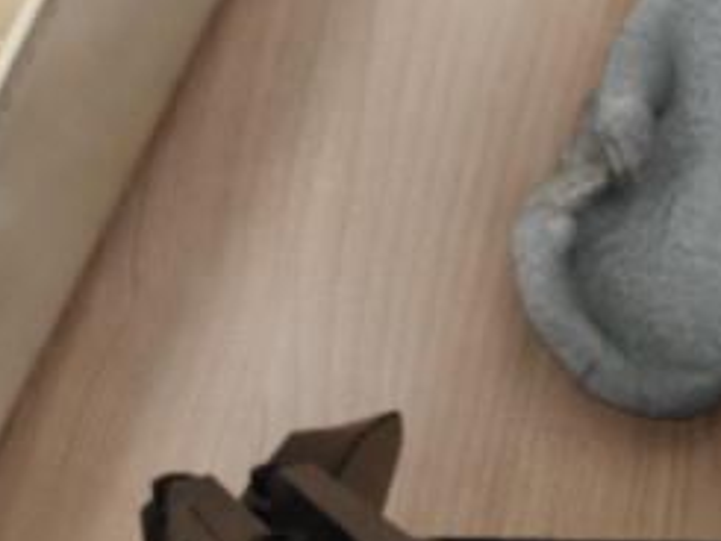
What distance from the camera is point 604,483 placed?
1.016 feet

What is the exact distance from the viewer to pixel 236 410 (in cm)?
34.9

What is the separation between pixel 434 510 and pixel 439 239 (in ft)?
0.24

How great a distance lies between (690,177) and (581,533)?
0.315 ft

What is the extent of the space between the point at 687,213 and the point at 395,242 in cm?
8.3

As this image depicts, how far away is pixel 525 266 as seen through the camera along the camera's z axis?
294mm

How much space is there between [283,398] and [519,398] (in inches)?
2.67

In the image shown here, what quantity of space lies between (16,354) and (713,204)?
0.20 meters

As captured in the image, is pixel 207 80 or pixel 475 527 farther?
pixel 207 80

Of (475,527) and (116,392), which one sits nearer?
(475,527)

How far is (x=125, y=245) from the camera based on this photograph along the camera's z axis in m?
0.37

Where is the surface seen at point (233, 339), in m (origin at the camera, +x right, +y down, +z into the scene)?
(-0.036, 0.020, 0.353)

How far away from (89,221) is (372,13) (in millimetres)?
100

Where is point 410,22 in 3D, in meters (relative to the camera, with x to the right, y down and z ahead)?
(0.015, -0.070, 0.351)

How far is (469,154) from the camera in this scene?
33.8cm

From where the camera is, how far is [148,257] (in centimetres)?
36.7

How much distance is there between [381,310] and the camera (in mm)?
340

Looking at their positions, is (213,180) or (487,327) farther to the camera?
(213,180)

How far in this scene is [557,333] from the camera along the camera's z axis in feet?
0.94

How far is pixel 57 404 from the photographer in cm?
37.0

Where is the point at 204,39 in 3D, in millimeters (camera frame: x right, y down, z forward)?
(-45, -68, 373)
